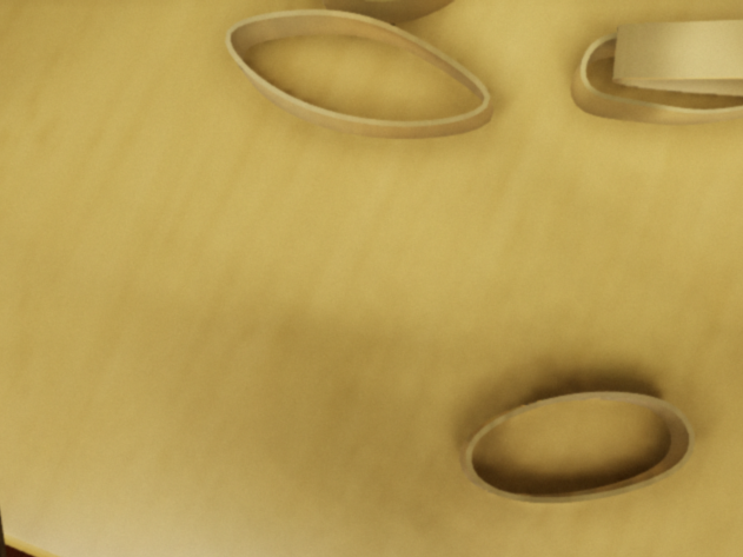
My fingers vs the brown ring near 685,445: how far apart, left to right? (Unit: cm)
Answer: 7.2 cm to the right
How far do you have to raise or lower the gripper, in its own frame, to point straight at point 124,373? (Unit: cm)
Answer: 5.8 cm down
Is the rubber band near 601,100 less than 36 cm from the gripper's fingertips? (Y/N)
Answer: Y
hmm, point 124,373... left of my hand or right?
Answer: Left
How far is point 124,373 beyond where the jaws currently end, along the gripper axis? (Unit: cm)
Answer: 10.9 cm
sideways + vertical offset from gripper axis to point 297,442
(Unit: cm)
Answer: 1.7 cm to the left and 7.1 cm down
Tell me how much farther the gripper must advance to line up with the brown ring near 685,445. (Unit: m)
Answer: 0.091 m
